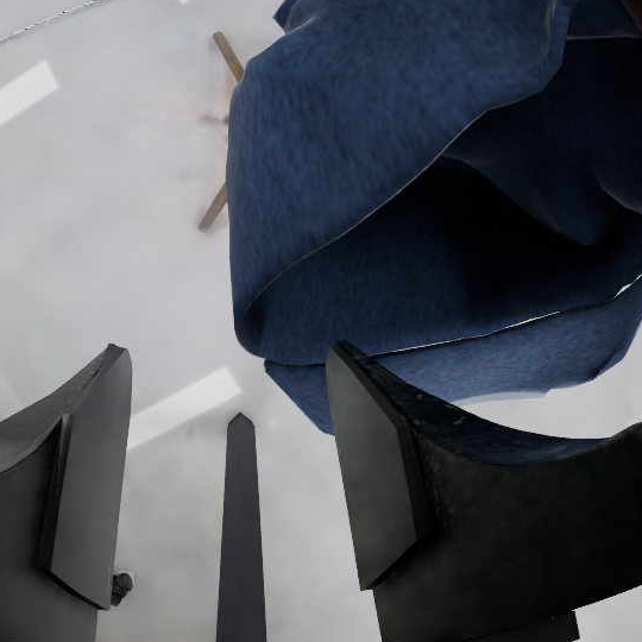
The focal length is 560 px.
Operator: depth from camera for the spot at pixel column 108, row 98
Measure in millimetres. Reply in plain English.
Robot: In camera coordinates, the spot at pixel column 108, row 98 has a depth of 990 millimeters.
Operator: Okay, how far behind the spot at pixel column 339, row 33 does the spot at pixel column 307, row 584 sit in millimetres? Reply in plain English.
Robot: Compared with the spot at pixel column 339, row 33, the spot at pixel column 307, row 584 is farther from the lens by 1241 millimeters.
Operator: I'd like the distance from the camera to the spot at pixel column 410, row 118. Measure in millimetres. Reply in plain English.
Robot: The depth of the spot at pixel column 410, row 118 is 84 millimeters.
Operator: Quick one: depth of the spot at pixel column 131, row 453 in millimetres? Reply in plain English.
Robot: The spot at pixel column 131, row 453 is at a depth of 1186 millimeters.
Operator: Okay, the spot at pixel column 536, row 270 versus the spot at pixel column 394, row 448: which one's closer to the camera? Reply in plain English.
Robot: Of the spot at pixel column 536, row 270 and the spot at pixel column 394, row 448, the shallower in depth is the spot at pixel column 394, row 448.
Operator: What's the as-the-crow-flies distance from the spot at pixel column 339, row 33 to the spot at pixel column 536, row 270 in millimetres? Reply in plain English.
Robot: The actual distance between the spot at pixel column 339, row 33 and the spot at pixel column 536, row 270 is close to 148 millimeters.
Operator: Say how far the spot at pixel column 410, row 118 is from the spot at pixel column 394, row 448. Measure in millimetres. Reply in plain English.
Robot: In the real scene, the spot at pixel column 410, row 118 and the spot at pixel column 394, row 448 are separated by 54 millimeters, point to point.
